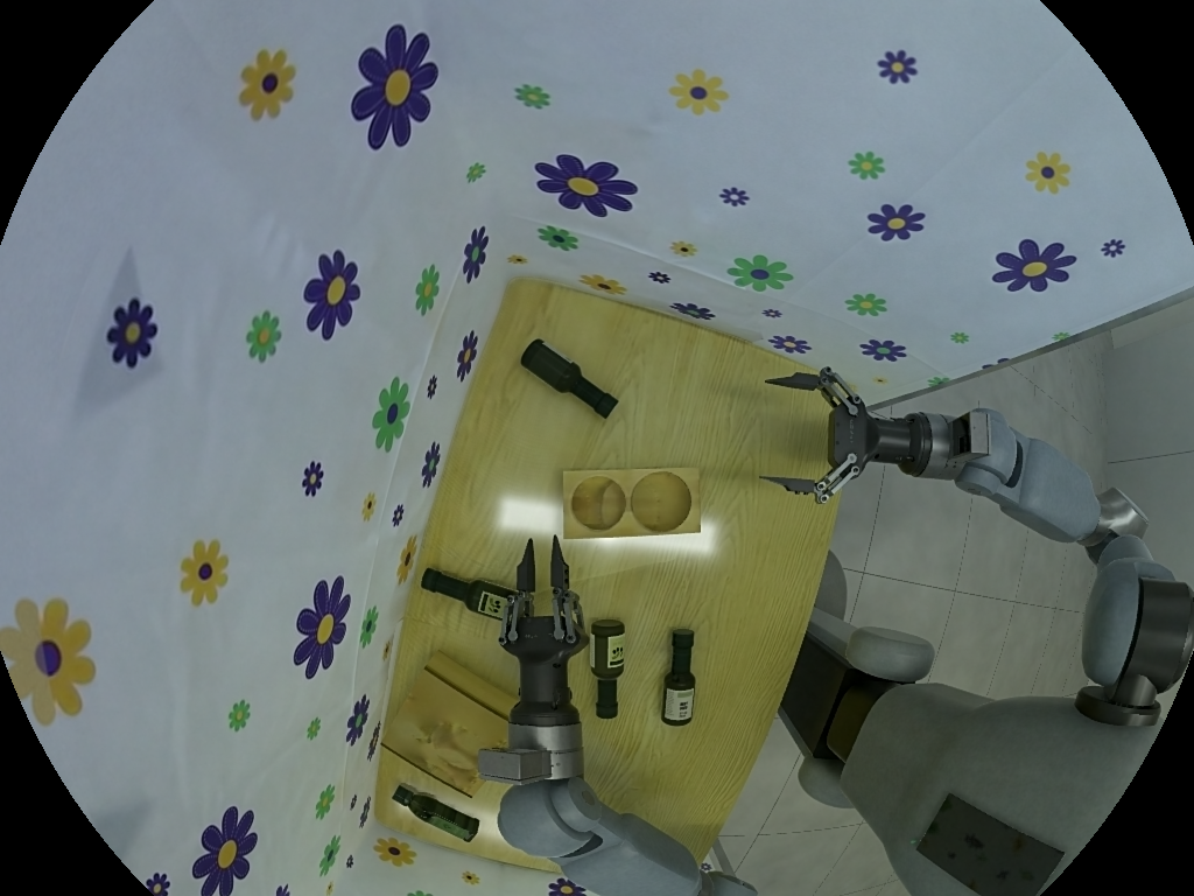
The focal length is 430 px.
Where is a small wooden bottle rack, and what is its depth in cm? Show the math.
Position in the image: (657, 502)
Edge pixels: (563, 505), (699, 501)
Apparent size = √((699 - 563)² + (505 - 501)²) = 136 px
Physical size ≈ 17.7 cm
Depth = focal length · physical size / apparent size = 430 · 17.7 / 136 = 56.0 cm
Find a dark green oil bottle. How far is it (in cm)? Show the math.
Position in the image: (550, 364)
Edge pixels: (526, 348), (613, 410)
Apparent size = √((613 - 526)² + (410 - 348)²) = 107 px
Physical size ≈ 14.5 cm
Depth = focal length · physical size / apparent size = 430 · 14.5 / 107 = 58.3 cm
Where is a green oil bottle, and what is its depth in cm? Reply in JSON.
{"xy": [430, 811], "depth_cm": 48.6}
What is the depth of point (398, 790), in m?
0.494
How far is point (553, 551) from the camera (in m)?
0.451
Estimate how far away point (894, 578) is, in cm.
136.4
